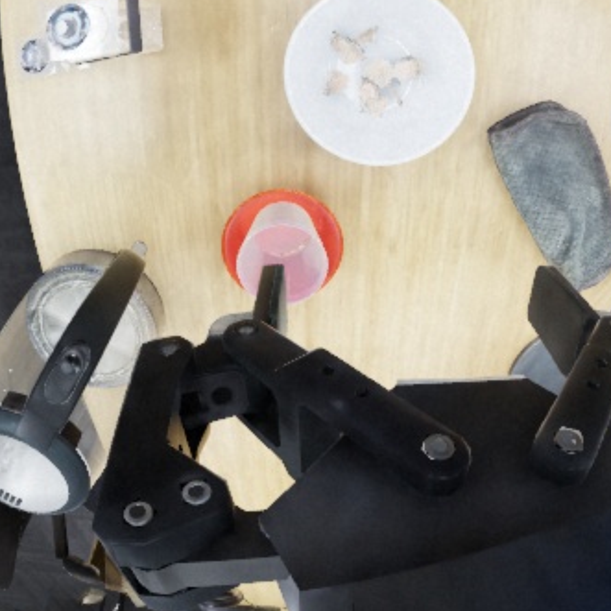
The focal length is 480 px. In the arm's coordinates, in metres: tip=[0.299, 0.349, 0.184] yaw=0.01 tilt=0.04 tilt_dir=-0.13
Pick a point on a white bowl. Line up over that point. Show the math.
White bowl: pixel (342, 120)
Spot straight below the gripper: (340, 138)
Error right in the picture: about 0.003 m
Error up in the picture: about 0.012 m
Picture right, in the arm's axes = (cos(yaw), sin(yaw)) = (cos(0.01), sin(0.01)) = (1.000, 0.010)
Picture up, in the arm's axes = (-sin(yaw), cos(yaw)) = (-0.010, 1.000)
Move = error right * picture right + error up * picture up = 0.003 * (1.000, 0.010) + 0.012 * (-0.010, 1.000) = (0.003, 0.012) m
Target = tip + move = (0.299, 0.349) + (0.003, 0.012) = (0.302, 0.361) m
Distance to move = sqrt(0.003^2 + 0.012^2) = 0.012 m
Lined up before the move (within 0.02 m)? 0.012 < 0.02, so yes
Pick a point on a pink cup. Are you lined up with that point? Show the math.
Pink cup: pixel (268, 244)
Spot straight below the gripper: (340, 138)
Error right in the picture: about -0.068 m
Error up in the picture: about -0.108 m
Picture right, in the arm's axes = (cos(yaw), sin(yaw)) = (cos(0.01), sin(0.01)) = (1.000, 0.010)
Picture up, in the arm's axes = (-sin(yaw), cos(yaw)) = (-0.010, 1.000)
Move = error right * picture right + error up * picture up = -0.068 * (1.000, 0.010) + (-0.108) * (-0.010, 1.000) = (-0.067, -0.109) m
Target = tip + move = (0.299, 0.349) + (-0.067, -0.109) = (0.232, 0.240) m
Distance to move = sqrt((-0.067)^2 + (-0.109)^2) = 0.128 m
Lined up (within 0.02 m)? 0.128 >= 0.02, so no
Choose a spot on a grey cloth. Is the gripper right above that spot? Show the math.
Grey cloth: pixel (543, 185)
Spot straight below the gripper: (340, 138)
Error right in the picture: about 0.209 m
Error up in the picture: about -0.043 m
Picture right, in the arm's axes = (cos(yaw), sin(yaw)) = (cos(0.01), sin(0.01)) = (1.000, 0.010)
Picture up, in the arm's axes = (-sin(yaw), cos(yaw)) = (-0.010, 1.000)
Move = error right * picture right + error up * picture up = 0.209 * (1.000, 0.010) + (-0.043) * (-0.010, 1.000) = (0.209, -0.041) m
Target = tip + move = (0.299, 0.349) + (0.209, -0.041) = (0.508, 0.308) m
Distance to move = sqrt(0.209^2 + (-0.041)^2) = 0.213 m
Lined up (within 0.02 m)? 0.213 >= 0.02, so no
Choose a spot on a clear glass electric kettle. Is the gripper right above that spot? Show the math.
Clear glass electric kettle: pixel (69, 392)
Spot straight below the gripper: (340, 138)
Error right in the picture: about -0.193 m
Error up in the picture: about -0.106 m
Picture right, in the arm's axes = (cos(yaw), sin(yaw)) = (cos(0.01), sin(0.01)) = (1.000, 0.010)
Picture up, in the arm's axes = (-sin(yaw), cos(yaw)) = (-0.010, 1.000)
Move = error right * picture right + error up * picture up = -0.193 * (1.000, 0.010) + (-0.106) * (-0.010, 1.000) = (-0.192, -0.108) m
Target = tip + move = (0.299, 0.349) + (-0.192, -0.108) = (0.107, 0.241) m
Distance to move = sqrt((-0.192)^2 + (-0.108)^2) = 0.220 m
Lined up (within 0.02 m)? 0.220 >= 0.02, so no
